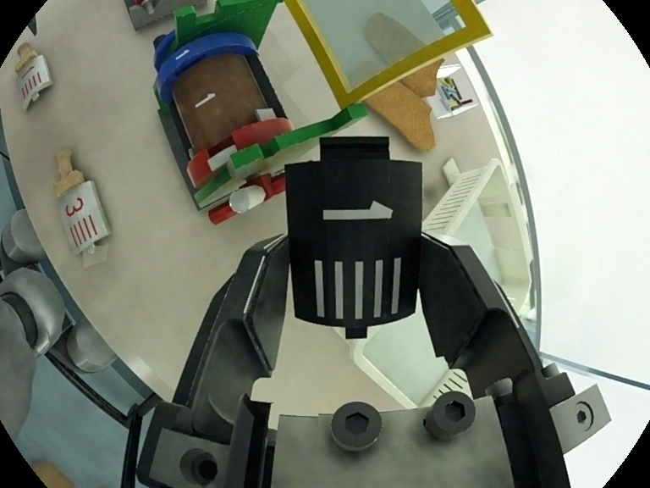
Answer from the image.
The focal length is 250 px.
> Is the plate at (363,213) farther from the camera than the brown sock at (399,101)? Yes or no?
no
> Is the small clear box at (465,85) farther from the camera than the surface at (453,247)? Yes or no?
yes
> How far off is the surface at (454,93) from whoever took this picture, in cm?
39.1 cm
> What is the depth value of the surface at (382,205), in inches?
3.2 in
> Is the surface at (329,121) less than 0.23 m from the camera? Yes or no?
yes
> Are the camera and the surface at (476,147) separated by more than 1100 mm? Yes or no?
no
